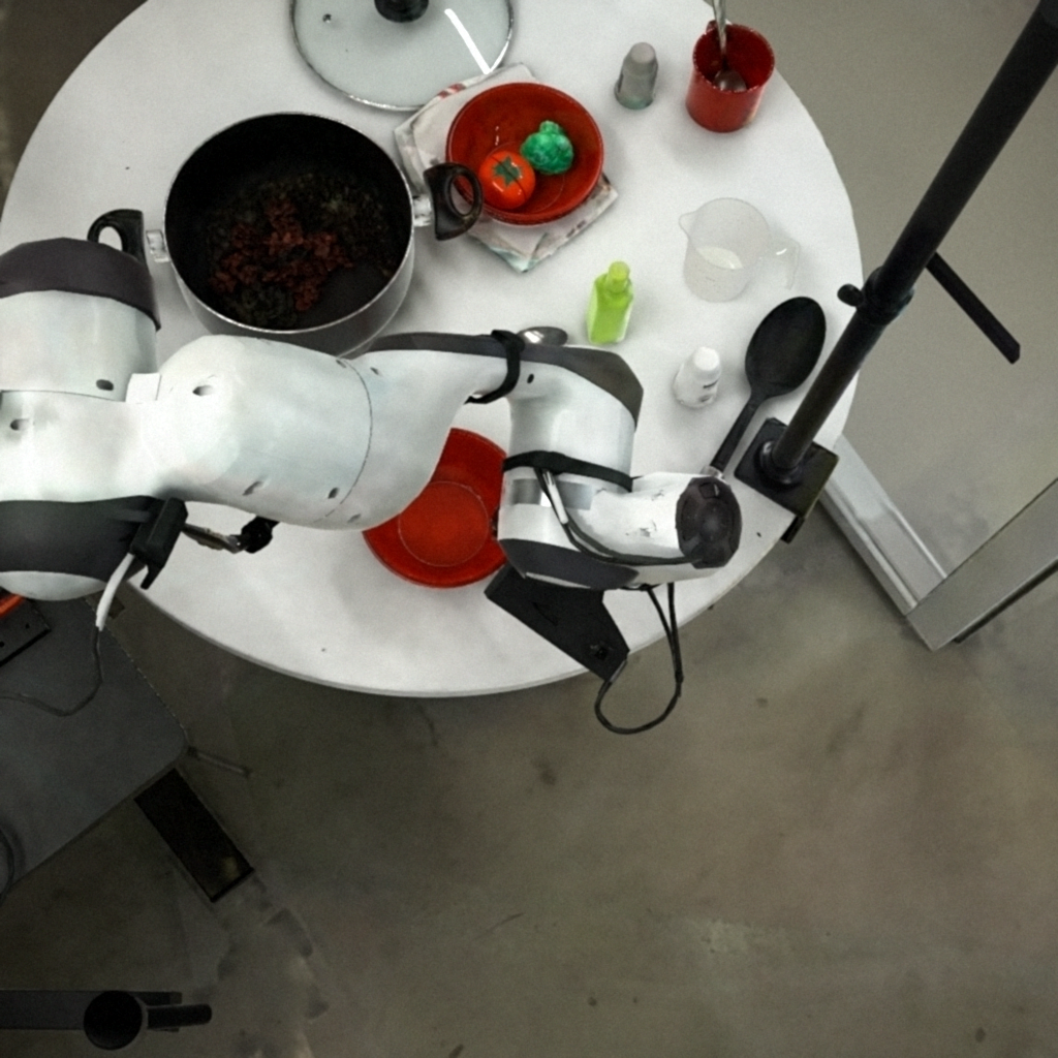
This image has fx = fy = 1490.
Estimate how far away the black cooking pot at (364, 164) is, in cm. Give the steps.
True size: about 25.6 cm
Opposite edges: (168, 188), (410, 276)
Size in pixels = sqrt((410 - 168)^2 + (276 - 188)^2) = 258 px
Depth = focal length * true size / size in pixels = 1490 * 25.6 / 258 = 147.8 cm
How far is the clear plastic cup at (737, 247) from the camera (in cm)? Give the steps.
True size: about 11.2 cm
Opposite edges: (686, 253), (797, 241)
Size in pixels = sqrt((797 - 686)^2 + (253 - 241)^2) = 112 px
Depth = focal length * true size / size in pixels = 1490 * 11.2 / 112 = 149.0 cm
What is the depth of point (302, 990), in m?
2.019
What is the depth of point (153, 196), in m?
1.567
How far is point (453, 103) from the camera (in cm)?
159.3
